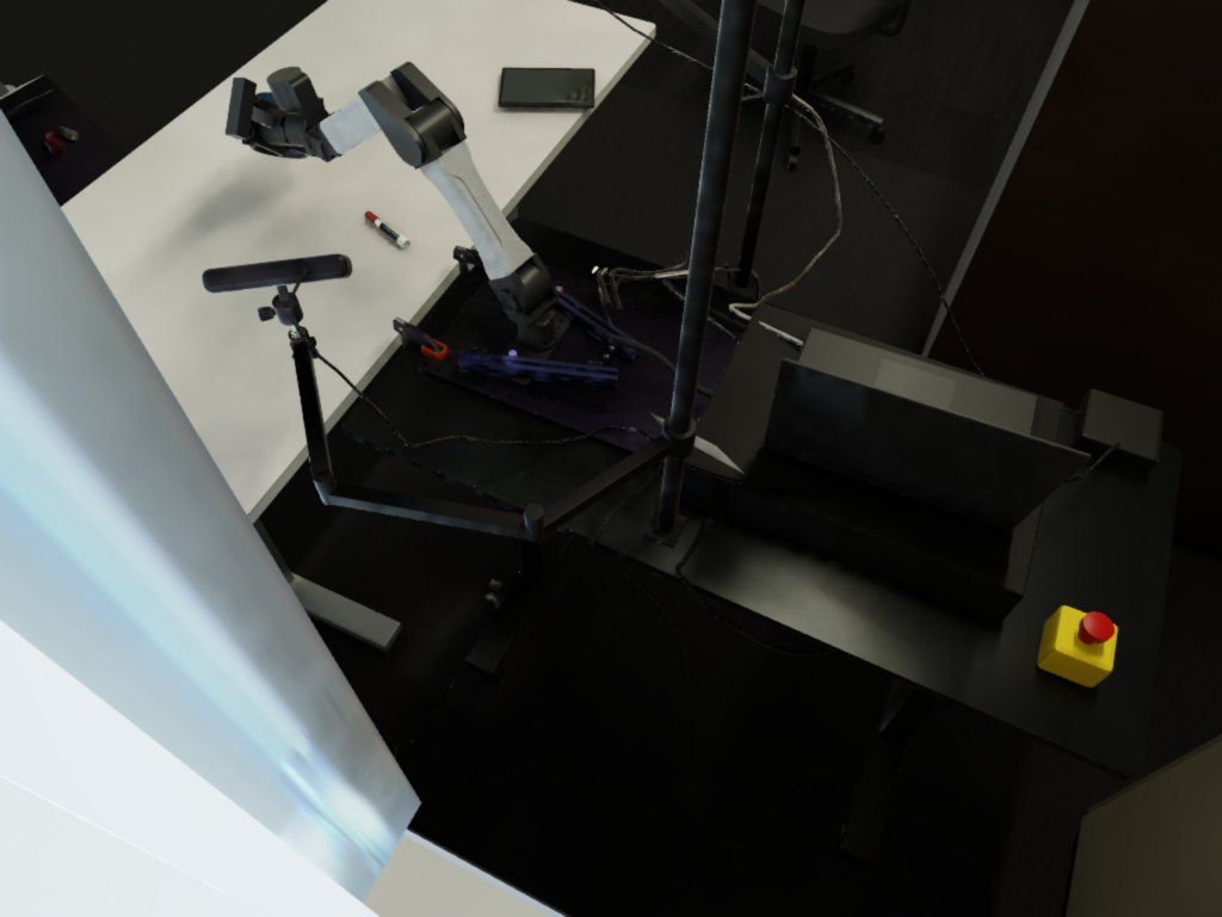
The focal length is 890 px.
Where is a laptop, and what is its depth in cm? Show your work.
Pixel: (861, 411)
Opposite edges: (776, 380), (1067, 478)
Span in pixels = √((1067 − 776)² + (478 − 380)²) = 307 px
Actual span ≈ 34.9 cm
Distance = focal length × actual span / span in pixels = 890 × 34.9 / 307 = 101.2 cm
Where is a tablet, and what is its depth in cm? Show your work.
Pixel: (561, 91)
Opposite edges: (500, 87), (595, 88)
Span in pixels = √((595 − 500)² + (88 − 87)²) = 95 px
Actual span ≈ 20.5 cm
Distance = focal length × actual span / span in pixels = 890 × 20.5 / 95 = 192.1 cm
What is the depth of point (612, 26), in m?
2.091
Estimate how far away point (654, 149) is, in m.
3.185
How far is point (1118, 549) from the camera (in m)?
1.281
